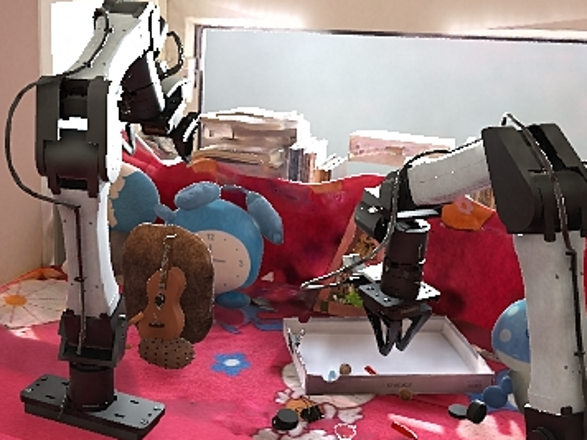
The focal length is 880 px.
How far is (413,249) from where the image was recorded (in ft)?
4.031

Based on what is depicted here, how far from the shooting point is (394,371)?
140.4cm

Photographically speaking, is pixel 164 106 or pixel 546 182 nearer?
pixel 546 182

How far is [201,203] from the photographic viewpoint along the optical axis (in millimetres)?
1560

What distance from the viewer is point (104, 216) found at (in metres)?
1.107

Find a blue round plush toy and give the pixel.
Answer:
[234,257]

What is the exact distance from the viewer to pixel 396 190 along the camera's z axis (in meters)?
1.187

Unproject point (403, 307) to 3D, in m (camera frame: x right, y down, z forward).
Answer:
(0.152, 0.122, 1.250)

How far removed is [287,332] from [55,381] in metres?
0.381

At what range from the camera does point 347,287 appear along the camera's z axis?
159.4 cm

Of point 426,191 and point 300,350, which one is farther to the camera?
point 300,350

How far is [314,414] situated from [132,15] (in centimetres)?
60.8

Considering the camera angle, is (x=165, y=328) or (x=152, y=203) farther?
(x=152, y=203)

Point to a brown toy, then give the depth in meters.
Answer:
[164,267], 1.351 meters

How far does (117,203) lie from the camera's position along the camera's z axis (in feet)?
5.290

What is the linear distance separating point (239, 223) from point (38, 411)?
0.525m

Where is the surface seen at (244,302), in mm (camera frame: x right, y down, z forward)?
(-89, 149, 1587)

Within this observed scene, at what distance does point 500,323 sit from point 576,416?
33.0cm

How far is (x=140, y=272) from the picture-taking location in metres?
1.410
